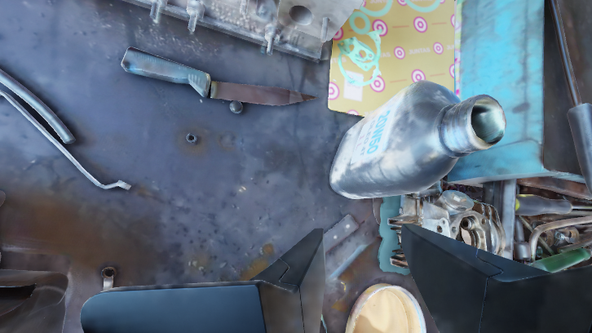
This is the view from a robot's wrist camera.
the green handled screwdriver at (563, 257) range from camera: 13.7 inches
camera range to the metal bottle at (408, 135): 7.7 inches
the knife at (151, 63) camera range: 13.0 inches
